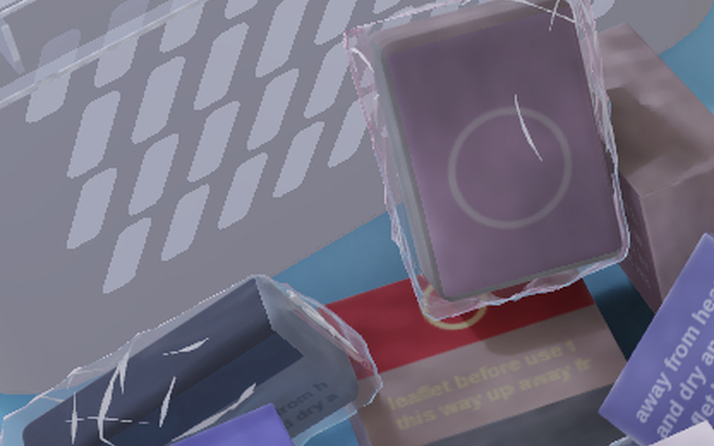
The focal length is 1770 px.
Input: Please compute the straight-line distance between the spot at pixel <606, 50> and the spot at pixel <411, 379>. [m] No need to be exact.
Output: 0.09
Input: Please compute the straight-line distance between the mauve packet near <520, 88> and the spot at pixel <622, 67>. [m] No need to be exact.
Output: 0.05
Input: Please compute the straight-line distance between the spot at pixel <704, 397> and the spot at pixel <484, 366>. [m] No need to be exact.
Output: 0.05
Input: Please compute the straight-line distance between the spot at pixel <695, 146> and the spot at pixel <515, 426>. [m] No need to be exact.
Output: 0.07
Input: distance from camera to the mauve packet near <520, 88>? [m] No need to be exact.
Output: 0.35
Input: How far does the camera sit from the spot at pixel <695, 146>? [m] No need to be exact.
Output: 0.36
Input: How far from the camera would you say the spot at pixel <606, 50> is? [m] No need to be exact.
Output: 0.40
Input: camera to the spot at pixel <622, 67> distance pls
[m] No need to be exact.
Output: 0.39
